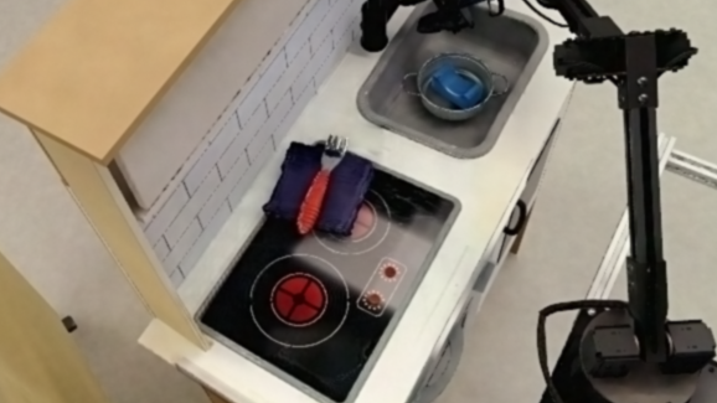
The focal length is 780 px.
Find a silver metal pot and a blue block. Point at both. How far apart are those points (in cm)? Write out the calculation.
Silver metal pot: pixel (472, 72), depth ≈ 107.2 cm
Blue block: pixel (452, 84), depth ≈ 104.6 cm
Difference across the image ≈ 3.9 cm
Depth difference = 107.2 - 104.6 = 2.6 cm
Straight-line distance = √(difference across the image² + depth difference²) = √(3.9² + 2.6²) = 4.7 cm
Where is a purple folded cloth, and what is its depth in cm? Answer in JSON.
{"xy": [342, 197], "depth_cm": 90.0}
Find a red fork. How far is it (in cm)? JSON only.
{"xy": [309, 201], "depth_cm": 88.9}
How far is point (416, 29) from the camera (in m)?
1.062
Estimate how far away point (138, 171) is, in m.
0.566
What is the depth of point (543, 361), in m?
0.743
